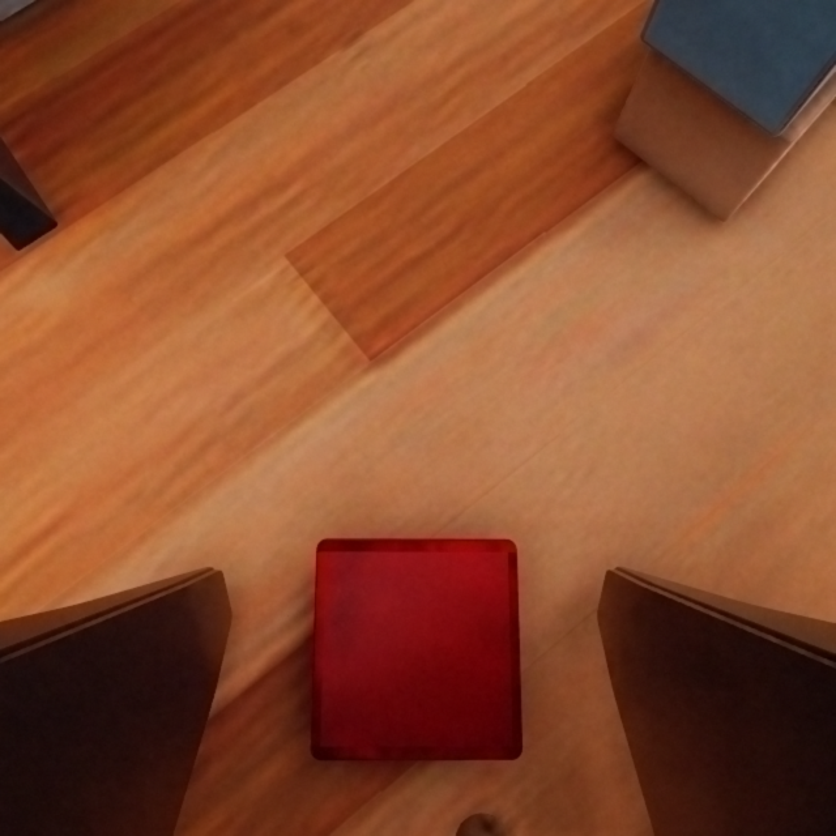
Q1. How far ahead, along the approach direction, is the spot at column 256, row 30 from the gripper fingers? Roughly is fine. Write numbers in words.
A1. four inches

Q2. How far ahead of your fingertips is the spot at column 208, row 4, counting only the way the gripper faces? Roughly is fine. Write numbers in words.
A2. four inches

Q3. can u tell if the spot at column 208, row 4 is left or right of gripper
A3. left

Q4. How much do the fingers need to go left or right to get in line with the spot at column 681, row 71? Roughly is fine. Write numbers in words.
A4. right by two inches

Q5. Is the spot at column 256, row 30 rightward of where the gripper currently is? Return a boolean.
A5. false

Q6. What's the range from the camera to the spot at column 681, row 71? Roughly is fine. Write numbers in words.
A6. five inches

